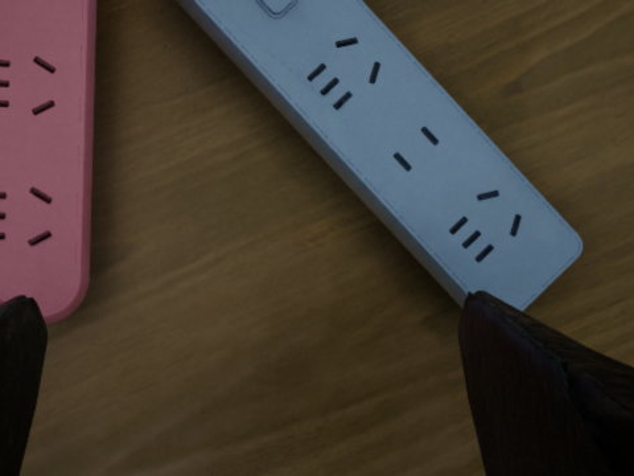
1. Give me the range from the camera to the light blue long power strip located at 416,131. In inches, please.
11.1 inches
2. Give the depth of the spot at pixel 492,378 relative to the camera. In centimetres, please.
13.1 centimetres
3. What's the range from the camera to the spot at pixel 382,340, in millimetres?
309 millimetres
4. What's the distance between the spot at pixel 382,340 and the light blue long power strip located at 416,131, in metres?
0.078 metres
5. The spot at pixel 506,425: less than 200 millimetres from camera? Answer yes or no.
yes
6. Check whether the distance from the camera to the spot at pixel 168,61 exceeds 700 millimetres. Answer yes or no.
no
